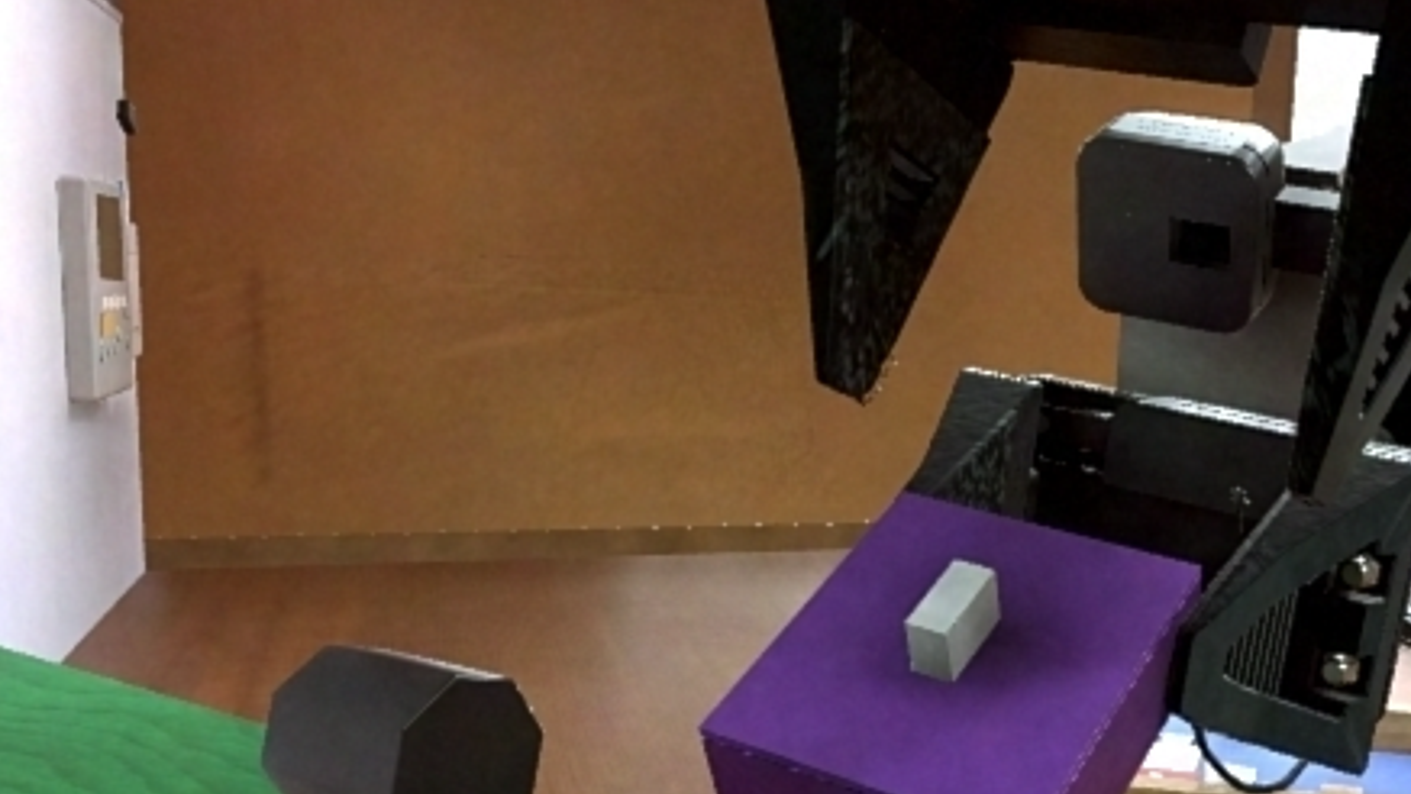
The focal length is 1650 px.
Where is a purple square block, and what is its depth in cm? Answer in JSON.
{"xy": [973, 766], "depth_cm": 26.2}
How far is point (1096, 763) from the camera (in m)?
0.269
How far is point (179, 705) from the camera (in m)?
0.204
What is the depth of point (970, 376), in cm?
38.0
